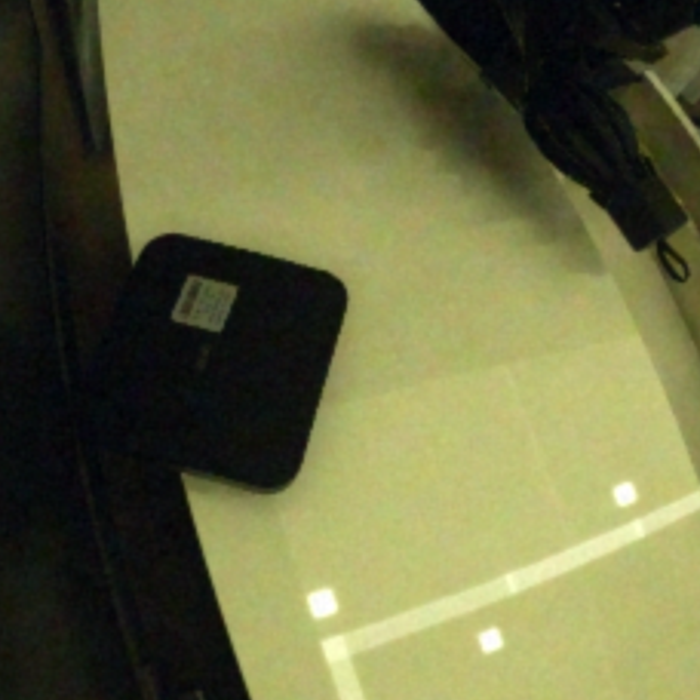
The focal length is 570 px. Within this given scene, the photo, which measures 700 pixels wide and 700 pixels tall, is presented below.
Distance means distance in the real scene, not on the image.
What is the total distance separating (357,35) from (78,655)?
45.1 centimetres

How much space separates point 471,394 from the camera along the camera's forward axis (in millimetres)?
296

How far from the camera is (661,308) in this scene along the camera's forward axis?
0.51 metres

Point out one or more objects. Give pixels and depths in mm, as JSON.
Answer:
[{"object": "black umbrella", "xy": [578, 105], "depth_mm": 294}]

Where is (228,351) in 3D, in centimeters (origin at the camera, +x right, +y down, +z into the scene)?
(-5.5, 0.0, 25.9)

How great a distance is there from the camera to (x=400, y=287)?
0.32 m

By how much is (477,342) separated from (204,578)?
480 millimetres

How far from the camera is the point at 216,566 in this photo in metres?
0.24

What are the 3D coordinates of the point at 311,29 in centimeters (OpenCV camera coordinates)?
(-3.0, -26.0, 41.3)

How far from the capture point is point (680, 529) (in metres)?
0.29

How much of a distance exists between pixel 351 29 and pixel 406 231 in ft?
0.70

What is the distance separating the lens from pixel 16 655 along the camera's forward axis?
10.6 centimetres

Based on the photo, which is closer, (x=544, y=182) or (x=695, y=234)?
(x=544, y=182)

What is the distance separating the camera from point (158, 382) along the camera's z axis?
0.25m

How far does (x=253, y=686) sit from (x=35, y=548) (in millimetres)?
124

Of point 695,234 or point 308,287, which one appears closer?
point 308,287

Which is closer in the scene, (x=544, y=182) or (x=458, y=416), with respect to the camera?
(x=458, y=416)

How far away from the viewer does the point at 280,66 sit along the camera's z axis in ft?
1.26
